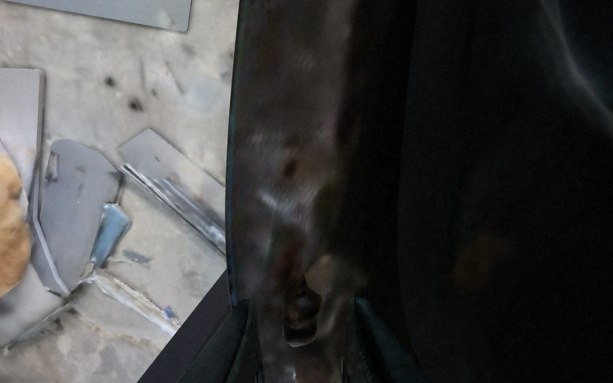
The light blue scrap seen at (106, 236) appears at a camera distance of 1.2 meters.
Between the off-white strip seen at (148, 307) and point (274, 335), the one closer to the camera is point (274, 335).
The range from the camera to the flat grey panel seen at (69, 191) is 1.2 meters.
When point (438, 137) and point (29, 319) are compared by distance to the camera, the closer is point (438, 137).
The distance between the lens and point (76, 237) is 1.3 meters.
distance from the flat grey panel seen at (69, 191) to point (84, 228) is roughly 0.1 meters
Between point (84, 228) and point (538, 84), the one that comes first in depth is point (538, 84).
Point (379, 239) appears at a camera distance of 0.1 meters.
